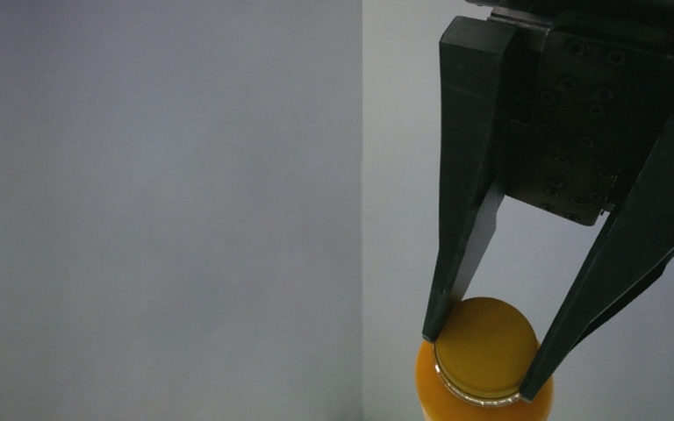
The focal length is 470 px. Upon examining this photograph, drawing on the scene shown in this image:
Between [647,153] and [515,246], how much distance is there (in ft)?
1.664

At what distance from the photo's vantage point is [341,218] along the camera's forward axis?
0.783 m

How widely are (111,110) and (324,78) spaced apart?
0.340 m

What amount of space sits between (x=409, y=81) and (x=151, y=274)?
0.477 m

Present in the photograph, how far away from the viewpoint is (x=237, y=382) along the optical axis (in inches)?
25.25

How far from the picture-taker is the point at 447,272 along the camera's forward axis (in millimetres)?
179

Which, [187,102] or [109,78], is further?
[187,102]

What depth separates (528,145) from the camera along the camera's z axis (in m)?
0.182

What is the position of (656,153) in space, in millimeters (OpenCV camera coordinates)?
(86, -15, 127)

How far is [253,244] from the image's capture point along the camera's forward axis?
658 millimetres

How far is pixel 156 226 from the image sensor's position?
56.1 centimetres

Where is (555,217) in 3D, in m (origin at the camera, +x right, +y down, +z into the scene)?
(0.276, 0.008, 0.597)

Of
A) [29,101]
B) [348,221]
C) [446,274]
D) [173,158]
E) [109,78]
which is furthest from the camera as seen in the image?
[348,221]

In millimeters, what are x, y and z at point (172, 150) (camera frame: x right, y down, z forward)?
(-200, -73, 574)

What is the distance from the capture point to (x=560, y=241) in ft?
1.946

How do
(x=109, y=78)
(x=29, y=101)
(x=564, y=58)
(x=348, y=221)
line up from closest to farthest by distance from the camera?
(x=564, y=58) < (x=29, y=101) < (x=109, y=78) < (x=348, y=221)

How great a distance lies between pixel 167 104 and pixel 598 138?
51.6 cm

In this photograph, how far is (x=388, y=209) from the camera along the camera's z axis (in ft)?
2.563

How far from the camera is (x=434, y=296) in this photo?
0.184 m

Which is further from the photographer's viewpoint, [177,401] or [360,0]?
[360,0]

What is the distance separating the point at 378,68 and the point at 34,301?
59.1 cm

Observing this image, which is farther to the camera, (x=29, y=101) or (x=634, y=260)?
(x=29, y=101)

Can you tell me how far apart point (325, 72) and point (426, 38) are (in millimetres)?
165
